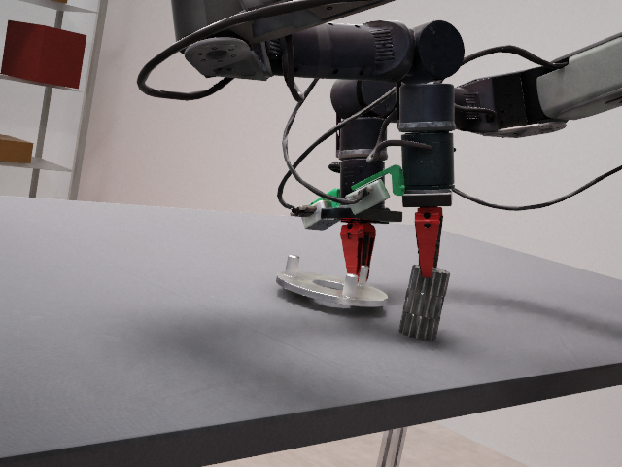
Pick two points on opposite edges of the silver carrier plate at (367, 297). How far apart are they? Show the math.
Physical size ≈ 12.7 cm
Edges: (277, 273), (374, 287)
Size in the image = sqrt((374 - 277)^2 + (287 - 273)^2) = 98 px
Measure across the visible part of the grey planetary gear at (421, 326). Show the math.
Physical size ≈ 4.1 cm
Edges: (400, 322), (437, 330)
Size in the image = sqrt((437 - 400)^2 + (330 - 322)^2) = 38 px
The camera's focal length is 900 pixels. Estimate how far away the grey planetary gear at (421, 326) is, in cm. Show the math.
Depth = focal length * physical size / size in the image = 900 * 4.1 / 38 = 97.1 cm
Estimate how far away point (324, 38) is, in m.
0.90
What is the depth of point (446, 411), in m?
0.82
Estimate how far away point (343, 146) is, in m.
1.12
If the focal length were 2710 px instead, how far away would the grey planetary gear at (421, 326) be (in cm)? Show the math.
Depth = focal length * physical size / size in the image = 2710 * 4.1 / 38 = 292.4 cm
